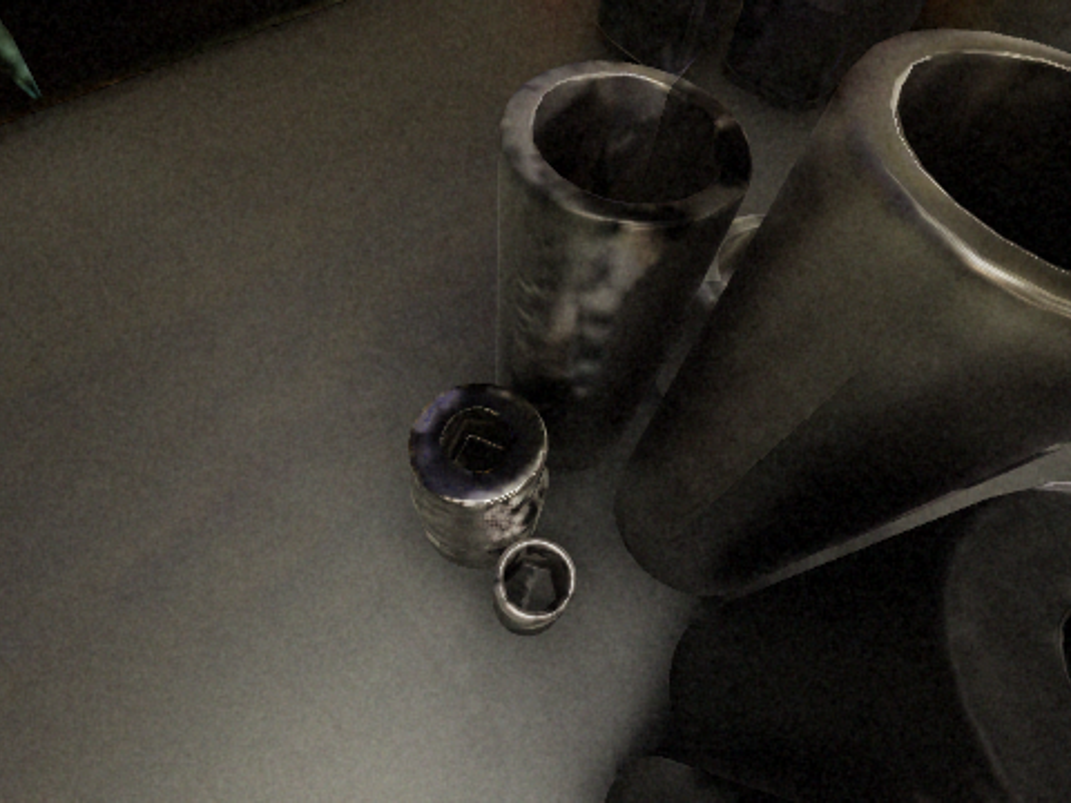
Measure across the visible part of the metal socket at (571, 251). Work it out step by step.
Actual span: about 2.5 cm
Edge pixels: (497, 214), (688, 309)
Span in the image = sqrt((688 - 497)^2 + (309 - 214)^2) = 213 px
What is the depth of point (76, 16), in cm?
15.9
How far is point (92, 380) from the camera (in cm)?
10.5
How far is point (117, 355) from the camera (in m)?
0.108
